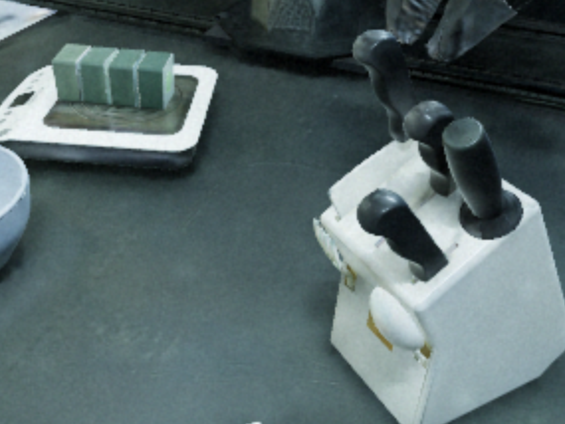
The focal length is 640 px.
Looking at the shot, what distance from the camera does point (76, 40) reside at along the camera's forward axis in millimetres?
717

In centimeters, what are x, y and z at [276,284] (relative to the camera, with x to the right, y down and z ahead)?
(-0.5, 4.6, 41.2)

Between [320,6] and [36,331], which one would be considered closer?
[36,331]

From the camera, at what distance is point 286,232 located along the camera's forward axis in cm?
45.5

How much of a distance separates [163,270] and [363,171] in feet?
0.591

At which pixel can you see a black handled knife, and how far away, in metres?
(399, 96), 0.269 metres

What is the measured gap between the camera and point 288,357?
1.192ft

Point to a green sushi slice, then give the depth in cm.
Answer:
(98,78), 50.5 cm

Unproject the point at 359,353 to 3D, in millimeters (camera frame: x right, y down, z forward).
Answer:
(40, 75, 344)

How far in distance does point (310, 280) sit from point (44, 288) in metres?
0.169

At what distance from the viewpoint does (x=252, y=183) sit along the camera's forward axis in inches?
19.82

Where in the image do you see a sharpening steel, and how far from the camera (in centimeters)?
(474, 155), 22.5 centimeters

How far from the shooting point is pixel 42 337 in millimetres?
361

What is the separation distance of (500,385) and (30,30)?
0.640 meters

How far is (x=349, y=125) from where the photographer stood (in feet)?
1.930

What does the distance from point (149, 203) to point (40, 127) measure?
0.355 ft

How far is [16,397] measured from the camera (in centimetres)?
32.7

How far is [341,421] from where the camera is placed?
33.2 centimetres

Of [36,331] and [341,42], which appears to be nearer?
[36,331]
